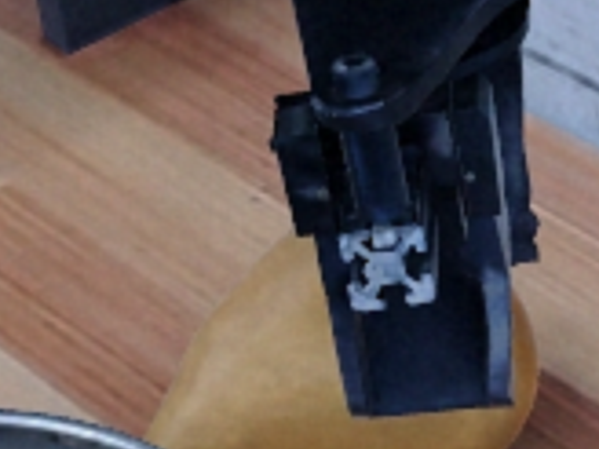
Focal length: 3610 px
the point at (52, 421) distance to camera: 20.9 in
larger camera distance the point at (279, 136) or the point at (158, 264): the point at (158, 264)
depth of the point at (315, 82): 16.4 in
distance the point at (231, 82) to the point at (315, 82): 11.1 in
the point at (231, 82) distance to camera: 27.5 in
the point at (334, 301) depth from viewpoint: 17.7 in
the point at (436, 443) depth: 22.3 in
